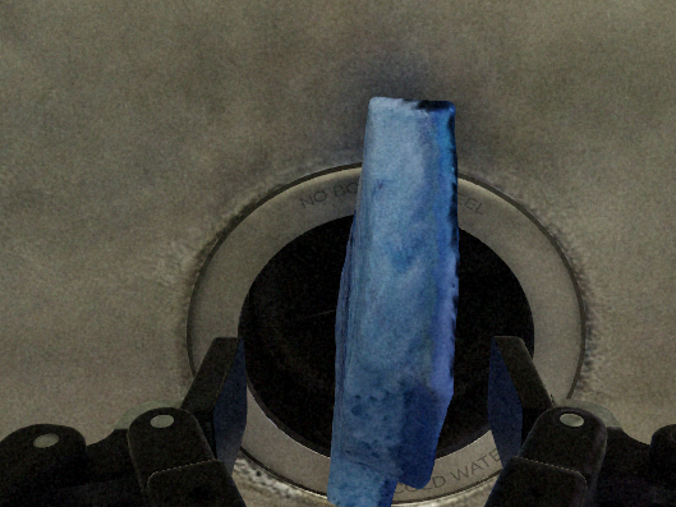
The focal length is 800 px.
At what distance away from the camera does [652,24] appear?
191mm

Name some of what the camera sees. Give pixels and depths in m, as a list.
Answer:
- blue sponge (394, 348): 0.139 m

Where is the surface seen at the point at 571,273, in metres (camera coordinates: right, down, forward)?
(0.066, 0.006, 0.224)

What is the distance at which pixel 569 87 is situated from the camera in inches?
7.85

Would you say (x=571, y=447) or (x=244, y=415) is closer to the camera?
(x=571, y=447)

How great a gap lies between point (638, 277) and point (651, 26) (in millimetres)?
69

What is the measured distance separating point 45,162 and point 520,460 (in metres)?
0.151

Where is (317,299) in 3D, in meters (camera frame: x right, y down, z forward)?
(-0.007, 0.015, 0.263)

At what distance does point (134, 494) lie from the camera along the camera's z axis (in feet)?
0.450

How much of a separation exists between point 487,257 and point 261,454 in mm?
96

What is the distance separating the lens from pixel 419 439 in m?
0.145

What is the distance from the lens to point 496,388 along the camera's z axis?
17.5 centimetres

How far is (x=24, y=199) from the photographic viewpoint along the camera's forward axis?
0.218 m

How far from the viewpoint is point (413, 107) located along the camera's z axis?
0.165 metres

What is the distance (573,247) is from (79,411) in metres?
0.155

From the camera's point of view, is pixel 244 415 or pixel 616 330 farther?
pixel 616 330

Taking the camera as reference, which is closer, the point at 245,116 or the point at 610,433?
the point at 610,433

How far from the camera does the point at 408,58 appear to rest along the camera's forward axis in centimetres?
19.8
